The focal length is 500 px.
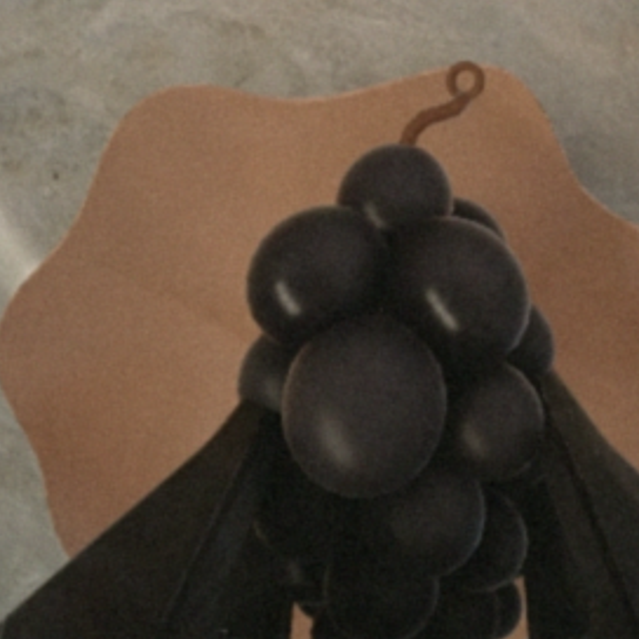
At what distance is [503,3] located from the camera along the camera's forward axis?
0.171 m

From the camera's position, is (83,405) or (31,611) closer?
(31,611)

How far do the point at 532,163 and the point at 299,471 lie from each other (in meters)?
0.115

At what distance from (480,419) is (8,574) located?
321mm

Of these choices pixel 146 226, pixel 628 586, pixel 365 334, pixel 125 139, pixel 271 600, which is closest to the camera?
pixel 628 586

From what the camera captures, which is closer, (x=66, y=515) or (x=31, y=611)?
(x=31, y=611)

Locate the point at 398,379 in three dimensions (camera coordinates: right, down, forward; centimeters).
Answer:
(1.0, 0.8, 6.5)

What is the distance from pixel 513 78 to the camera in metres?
0.114

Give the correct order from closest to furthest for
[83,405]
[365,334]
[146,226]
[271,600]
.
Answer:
1. [365,334]
2. [271,600]
3. [146,226]
4. [83,405]

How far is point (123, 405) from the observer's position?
18.5 cm

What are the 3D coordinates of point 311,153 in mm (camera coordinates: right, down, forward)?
(-3, -50, 144)

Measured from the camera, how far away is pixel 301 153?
14.3 centimetres

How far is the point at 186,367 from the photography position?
0.195 metres

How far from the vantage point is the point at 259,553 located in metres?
0.094

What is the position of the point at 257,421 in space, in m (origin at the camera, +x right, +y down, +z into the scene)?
(-0.011, 0.017, 0.082)

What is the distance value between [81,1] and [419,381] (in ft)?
0.711

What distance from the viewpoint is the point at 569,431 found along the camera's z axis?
0.232ft

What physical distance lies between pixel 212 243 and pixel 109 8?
4.67 inches

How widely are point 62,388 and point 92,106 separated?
0.376 feet

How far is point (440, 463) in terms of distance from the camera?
7.4 cm

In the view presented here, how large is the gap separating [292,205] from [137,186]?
2.05 inches

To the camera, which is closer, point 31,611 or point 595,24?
point 31,611

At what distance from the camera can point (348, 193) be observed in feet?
0.263
